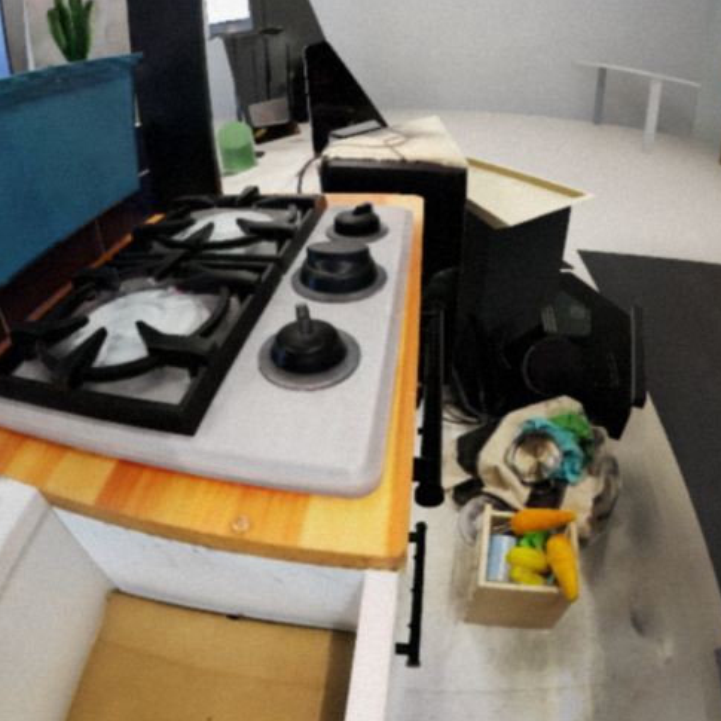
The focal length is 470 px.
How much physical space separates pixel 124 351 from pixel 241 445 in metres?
0.09

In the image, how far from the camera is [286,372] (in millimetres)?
211

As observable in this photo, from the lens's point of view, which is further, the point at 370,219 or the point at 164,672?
the point at 370,219

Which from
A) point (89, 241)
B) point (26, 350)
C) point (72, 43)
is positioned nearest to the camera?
point (26, 350)

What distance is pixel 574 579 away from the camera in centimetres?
51.9

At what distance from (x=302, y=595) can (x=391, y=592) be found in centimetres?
5.2

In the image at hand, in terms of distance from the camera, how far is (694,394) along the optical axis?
968 mm

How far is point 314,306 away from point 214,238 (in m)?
0.12

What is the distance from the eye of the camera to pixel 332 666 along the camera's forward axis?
0.19 meters

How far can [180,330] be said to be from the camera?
233mm

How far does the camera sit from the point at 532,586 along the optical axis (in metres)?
0.54

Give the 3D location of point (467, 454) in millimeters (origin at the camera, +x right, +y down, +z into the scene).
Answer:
(197, 176, 849)

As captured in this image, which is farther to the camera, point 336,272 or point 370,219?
point 370,219

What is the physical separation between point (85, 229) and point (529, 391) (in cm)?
85.8

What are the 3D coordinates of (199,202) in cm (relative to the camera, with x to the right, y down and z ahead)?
(-13.8, -13.2, 36.9)

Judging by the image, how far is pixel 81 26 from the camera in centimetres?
25.8

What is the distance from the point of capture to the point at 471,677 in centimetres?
56.3
